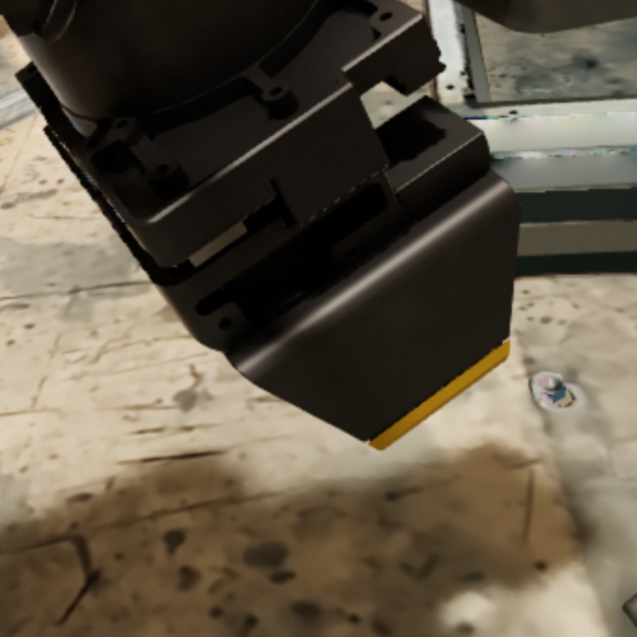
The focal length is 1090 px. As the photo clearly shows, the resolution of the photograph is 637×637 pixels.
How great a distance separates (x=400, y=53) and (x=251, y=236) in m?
0.039

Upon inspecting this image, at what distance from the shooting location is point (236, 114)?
7.33 inches

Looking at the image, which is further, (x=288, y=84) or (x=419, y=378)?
(x=419, y=378)

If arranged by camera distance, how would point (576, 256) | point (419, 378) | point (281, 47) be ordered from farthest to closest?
point (576, 256), point (419, 378), point (281, 47)

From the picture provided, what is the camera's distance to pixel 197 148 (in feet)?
0.603

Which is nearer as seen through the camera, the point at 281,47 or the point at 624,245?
the point at 281,47

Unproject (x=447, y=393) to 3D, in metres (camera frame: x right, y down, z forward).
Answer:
(0.026, 0.015, 0.217)

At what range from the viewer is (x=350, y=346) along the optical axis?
0.648 feet

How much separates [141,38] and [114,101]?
1.5 cm

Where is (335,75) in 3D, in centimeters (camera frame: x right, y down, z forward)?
(0.3, -3.9, 17.5)

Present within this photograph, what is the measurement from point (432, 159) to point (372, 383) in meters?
0.044

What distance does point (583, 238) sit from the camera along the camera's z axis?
58.4 centimetres

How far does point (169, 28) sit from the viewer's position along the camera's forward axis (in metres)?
0.178

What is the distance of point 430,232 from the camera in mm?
197

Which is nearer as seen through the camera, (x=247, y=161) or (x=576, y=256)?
(x=247, y=161)

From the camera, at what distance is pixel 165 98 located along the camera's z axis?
18.7 cm

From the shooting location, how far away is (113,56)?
182 millimetres

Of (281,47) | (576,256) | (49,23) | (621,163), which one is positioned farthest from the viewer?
(576,256)

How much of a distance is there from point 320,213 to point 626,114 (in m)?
0.401

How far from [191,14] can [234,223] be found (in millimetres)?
36

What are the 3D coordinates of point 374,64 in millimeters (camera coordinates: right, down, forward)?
(9, -42, 177)

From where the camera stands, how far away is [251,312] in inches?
7.74
